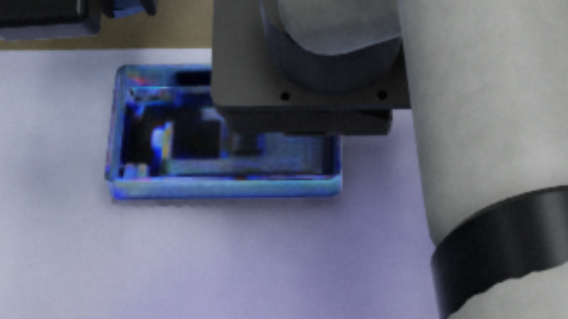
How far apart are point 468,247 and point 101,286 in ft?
1.126

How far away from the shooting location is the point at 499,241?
1.129 ft

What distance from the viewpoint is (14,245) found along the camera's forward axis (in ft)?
2.230

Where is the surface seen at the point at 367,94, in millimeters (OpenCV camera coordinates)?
(34, -27, 587)

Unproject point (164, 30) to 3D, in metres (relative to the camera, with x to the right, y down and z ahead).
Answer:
(-0.063, -0.068, 0.754)

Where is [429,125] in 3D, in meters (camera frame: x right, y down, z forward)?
(0.039, -0.009, 0.378)

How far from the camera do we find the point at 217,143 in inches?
27.63

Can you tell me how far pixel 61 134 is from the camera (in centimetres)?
71.6

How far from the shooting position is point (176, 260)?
67.3cm

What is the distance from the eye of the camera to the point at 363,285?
662mm

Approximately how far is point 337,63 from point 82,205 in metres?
0.189

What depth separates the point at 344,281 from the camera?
0.664m

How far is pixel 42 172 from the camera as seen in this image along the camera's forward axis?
2.308 ft

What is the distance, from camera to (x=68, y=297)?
2.175 feet
